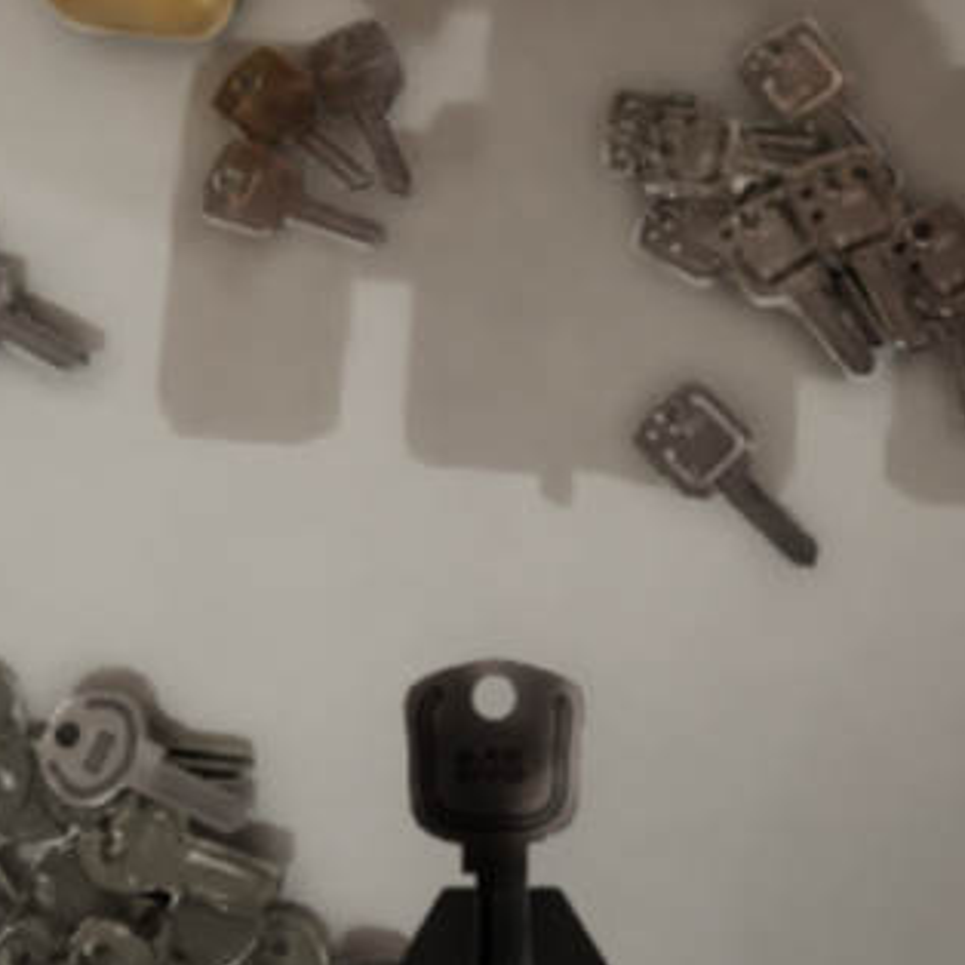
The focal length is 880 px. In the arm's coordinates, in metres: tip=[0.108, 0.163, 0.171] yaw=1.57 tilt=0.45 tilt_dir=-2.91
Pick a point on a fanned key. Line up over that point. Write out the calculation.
Fanned key: at (284, 99)
Spot straight below the gripper: (537, 786)
Offset right in the image ~ -0.059 m
Offset up in the image ~ 0.156 m
Image right, in the arm's axes = (cos(yaw), sin(yaw)) = (cos(1.57), sin(1.57)) = (0.001, 1.000)
Image up, in the arm's axes = (-sin(yaw), cos(yaw)) = (-1.000, 0.001)
Move = offset right * image right + offset up * image up = -0.059 * (0.001, 1.000) + 0.156 * (-1.000, 0.001) = (-0.156, -0.059) m
Target = tip + move = (0.108, 0.163) + (-0.156, -0.059) = (-0.048, 0.104) m
Distance to move = sqrt((-0.156)**2 + (-0.059)**2) = 0.167 m
Lined up already (within 0.02 m)? 0.167 >= 0.02, so no
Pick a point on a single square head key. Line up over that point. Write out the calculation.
Single square head key: at (674, 450)
Spot straight below the gripper: (537, 786)
Offset right in the image ~ 0.030 m
Offset up in the image ~ 0.069 m
Image right, in the arm's axes = (cos(yaw), sin(yaw)) = (cos(1.57), sin(1.57)) = (0.001, 1.000)
Image up, in the arm's axes = (-sin(yaw), cos(yaw)) = (-1.000, 0.001)
Move = offset right * image right + offset up * image up = 0.030 * (0.001, 1.000) + 0.069 * (-1.000, 0.001) = (-0.069, 0.030) m
Target = tip + move = (0.108, 0.163) + (-0.069, 0.030) = (0.039, 0.193) m
Distance to move = sqrt((-0.069)**2 + 0.030**2) = 0.075 m
Lined up already (within 0.02 m)? 0.075 >= 0.02, so no
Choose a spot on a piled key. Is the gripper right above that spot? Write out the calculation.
Piled key: at (751, 262)
Spot straight below the gripper: (537, 786)
Offset right in the image ~ 0.047 m
Offset up in the image ~ 0.109 m
Image right, in the arm's axes = (cos(yaw), sin(yaw)) = (cos(1.57), sin(1.57)) = (0.001, 1.000)
Image up, in the arm's axes = (-sin(yaw), cos(yaw)) = (-1.000, 0.001)
Move = offset right * image right + offset up * image up = 0.047 * (0.001, 1.000) + 0.109 * (-1.000, 0.001) = (-0.109, 0.047) m
Target = tip + move = (0.108, 0.163) + (-0.109, 0.047) = (-0.001, 0.210) m
Distance to move = sqrt((-0.109)**2 + 0.047**2) = 0.119 m
Lined up (within 0.02 m)? 0.119 >= 0.02, so no
